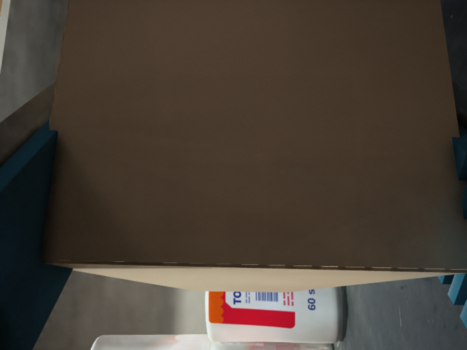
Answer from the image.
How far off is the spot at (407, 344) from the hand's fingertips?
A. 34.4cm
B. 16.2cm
A
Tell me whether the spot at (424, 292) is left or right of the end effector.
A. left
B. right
B
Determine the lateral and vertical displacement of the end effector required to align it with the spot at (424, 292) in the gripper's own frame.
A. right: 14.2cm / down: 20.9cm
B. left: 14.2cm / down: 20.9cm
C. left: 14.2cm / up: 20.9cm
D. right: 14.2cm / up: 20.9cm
A
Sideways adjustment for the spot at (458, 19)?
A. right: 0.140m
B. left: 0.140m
A
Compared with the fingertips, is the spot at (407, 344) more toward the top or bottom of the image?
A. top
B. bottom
B
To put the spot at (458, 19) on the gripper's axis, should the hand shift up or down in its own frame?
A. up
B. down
B
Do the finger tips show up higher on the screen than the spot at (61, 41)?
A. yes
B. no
B
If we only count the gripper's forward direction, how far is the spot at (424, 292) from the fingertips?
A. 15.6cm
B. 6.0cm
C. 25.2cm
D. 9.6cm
A
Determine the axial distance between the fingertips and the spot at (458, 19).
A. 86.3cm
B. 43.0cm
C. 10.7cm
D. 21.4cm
D
